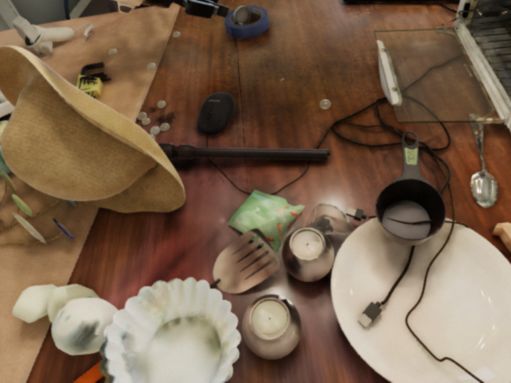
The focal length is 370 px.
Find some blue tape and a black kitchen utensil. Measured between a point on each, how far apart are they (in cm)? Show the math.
Blue tape: at (232, 32), depth ≈ 88.9 cm
Black kitchen utensil: at (416, 191), depth ≈ 49.9 cm
Offset in the image plane ≈ 44.9 cm
Depth offset = 88.9 - 49.9 = 39.0 cm
Total distance = √(offset in the image plane² + depth offset²) = √(44.9² + 39.0²) = 59.5 cm
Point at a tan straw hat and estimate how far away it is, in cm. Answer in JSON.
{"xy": [52, 147], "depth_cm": 47.5}
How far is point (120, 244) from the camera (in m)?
0.565
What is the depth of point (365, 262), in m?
0.492
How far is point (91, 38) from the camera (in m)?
0.979
